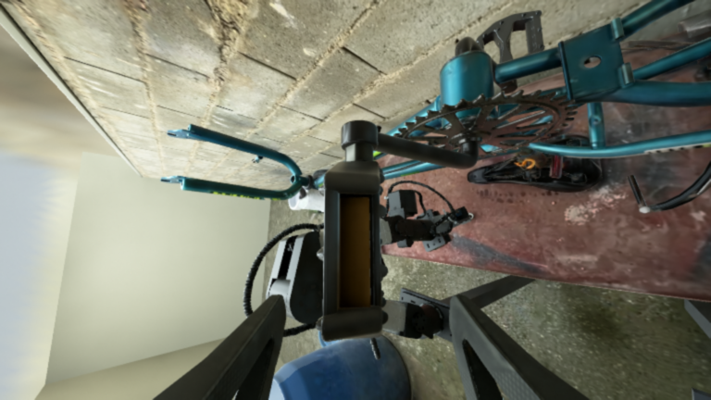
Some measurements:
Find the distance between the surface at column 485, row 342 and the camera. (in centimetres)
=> approximately 6.8 cm
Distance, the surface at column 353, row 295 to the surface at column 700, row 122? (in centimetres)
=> approximately 72.4 cm
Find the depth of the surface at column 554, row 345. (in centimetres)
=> approximately 105.1 cm
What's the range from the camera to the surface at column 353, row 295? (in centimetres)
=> approximately 9.6 cm
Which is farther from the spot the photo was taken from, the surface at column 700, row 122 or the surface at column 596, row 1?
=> the surface at column 596, row 1
